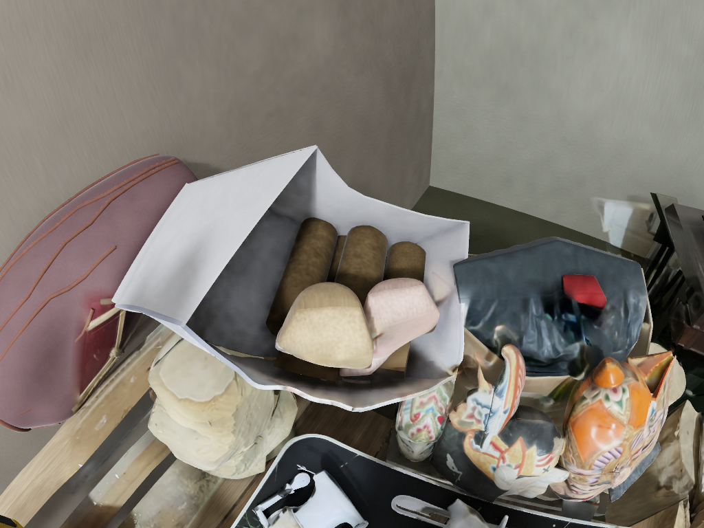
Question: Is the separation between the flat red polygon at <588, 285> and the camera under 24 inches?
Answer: Yes.

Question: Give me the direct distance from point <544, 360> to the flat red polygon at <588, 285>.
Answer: Estimated: 4.4 inches.

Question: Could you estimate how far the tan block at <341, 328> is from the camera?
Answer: Looks like 10.8 inches.

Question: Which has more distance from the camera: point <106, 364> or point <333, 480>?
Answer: Point <106, 364> is farther.

